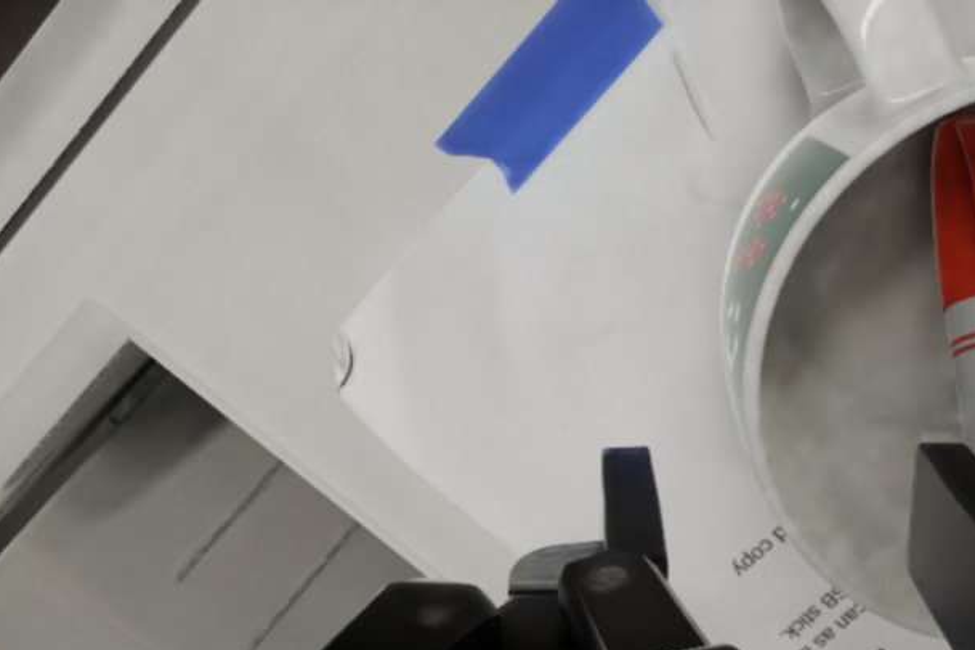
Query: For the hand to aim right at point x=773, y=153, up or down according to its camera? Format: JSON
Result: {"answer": "up"}
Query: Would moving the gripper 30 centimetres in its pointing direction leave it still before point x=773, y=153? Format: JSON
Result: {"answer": false}
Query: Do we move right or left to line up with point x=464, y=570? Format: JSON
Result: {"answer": "left"}
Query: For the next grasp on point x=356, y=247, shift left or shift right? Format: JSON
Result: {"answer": "left"}
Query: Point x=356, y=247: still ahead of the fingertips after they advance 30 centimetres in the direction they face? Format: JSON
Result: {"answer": false}
